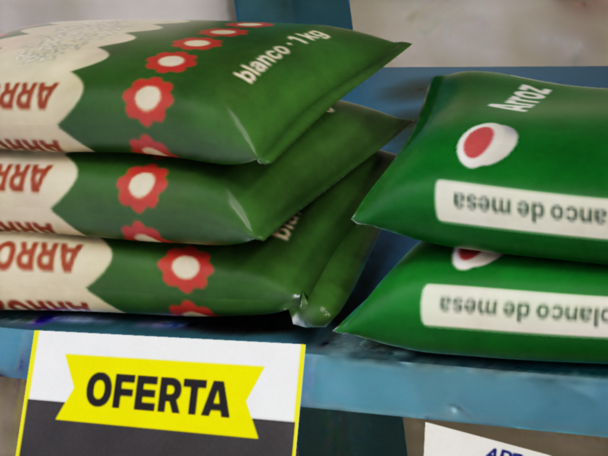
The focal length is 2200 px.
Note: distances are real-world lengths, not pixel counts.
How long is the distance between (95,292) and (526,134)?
0.747ft

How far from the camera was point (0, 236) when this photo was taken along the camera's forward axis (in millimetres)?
1050

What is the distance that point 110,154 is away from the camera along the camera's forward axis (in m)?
1.019

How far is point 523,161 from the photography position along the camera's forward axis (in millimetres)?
898

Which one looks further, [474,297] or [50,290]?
[50,290]

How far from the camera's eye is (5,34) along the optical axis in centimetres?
109.5

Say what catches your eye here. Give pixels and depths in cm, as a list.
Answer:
- green rice bag (238, 73): 98.7 cm

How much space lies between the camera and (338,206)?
1023 millimetres

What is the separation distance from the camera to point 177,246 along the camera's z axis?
1.009 meters

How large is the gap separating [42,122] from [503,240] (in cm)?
24.2

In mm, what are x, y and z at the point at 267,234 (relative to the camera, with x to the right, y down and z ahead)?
(-16, 3, 966)

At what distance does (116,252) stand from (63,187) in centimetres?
3.9

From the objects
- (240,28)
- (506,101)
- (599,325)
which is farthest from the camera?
(240,28)

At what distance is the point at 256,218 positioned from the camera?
971 millimetres

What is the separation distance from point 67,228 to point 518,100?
22.0 centimetres

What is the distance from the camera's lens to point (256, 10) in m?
1.351

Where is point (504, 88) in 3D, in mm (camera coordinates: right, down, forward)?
(90, -63, 993)

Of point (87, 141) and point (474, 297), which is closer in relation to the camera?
point (474, 297)
